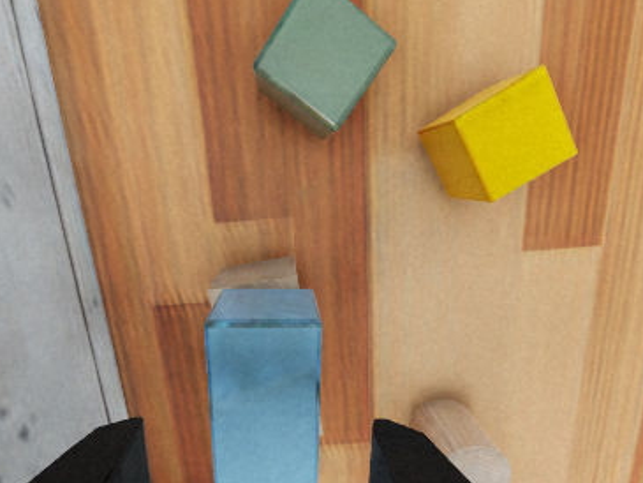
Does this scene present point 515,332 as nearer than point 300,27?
No

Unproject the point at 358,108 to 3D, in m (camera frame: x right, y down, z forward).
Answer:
(0.012, -0.047, 0.139)

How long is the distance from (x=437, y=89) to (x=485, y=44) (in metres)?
0.020

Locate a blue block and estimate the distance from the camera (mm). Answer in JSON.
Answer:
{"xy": [279, 364], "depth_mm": 89}

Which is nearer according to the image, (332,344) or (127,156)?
(127,156)

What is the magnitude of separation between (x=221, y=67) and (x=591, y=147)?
5.44 inches

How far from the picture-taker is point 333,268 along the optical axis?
14.8 cm

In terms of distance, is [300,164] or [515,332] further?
[515,332]

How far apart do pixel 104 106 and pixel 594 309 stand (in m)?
0.208

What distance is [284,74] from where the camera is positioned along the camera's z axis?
107 millimetres

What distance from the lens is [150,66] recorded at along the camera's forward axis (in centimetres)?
12.8

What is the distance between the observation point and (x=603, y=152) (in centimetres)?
15.2

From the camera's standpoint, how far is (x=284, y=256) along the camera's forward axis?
0.145 meters

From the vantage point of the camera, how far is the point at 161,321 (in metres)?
0.143

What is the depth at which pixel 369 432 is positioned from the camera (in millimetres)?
163

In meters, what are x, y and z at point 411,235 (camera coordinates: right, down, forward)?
(0.034, -0.002, 0.149)

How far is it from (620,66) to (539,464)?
0.550 feet

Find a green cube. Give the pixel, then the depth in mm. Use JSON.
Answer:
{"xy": [326, 48], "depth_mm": 107}

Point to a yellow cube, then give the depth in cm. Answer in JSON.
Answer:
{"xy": [483, 156], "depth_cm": 11.6}

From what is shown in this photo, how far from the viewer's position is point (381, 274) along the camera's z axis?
5.93 inches
